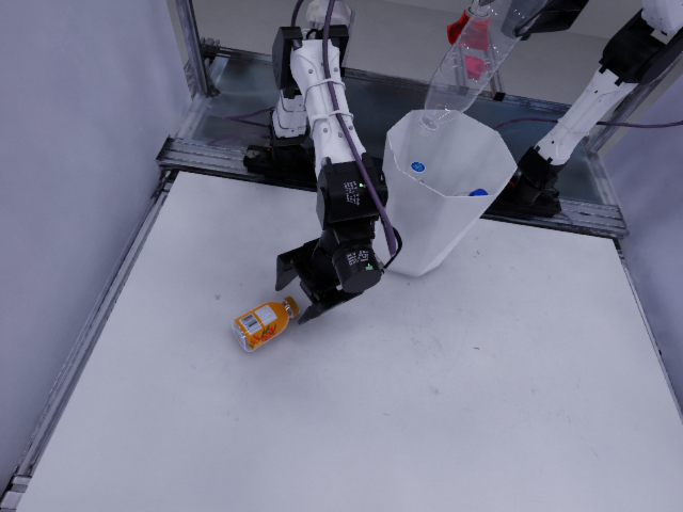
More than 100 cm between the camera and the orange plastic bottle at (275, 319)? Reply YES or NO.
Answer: NO.
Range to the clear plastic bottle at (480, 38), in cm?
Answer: Maybe 42.8 cm.
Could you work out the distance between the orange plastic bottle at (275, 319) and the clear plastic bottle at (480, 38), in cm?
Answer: Looks like 51.7 cm.
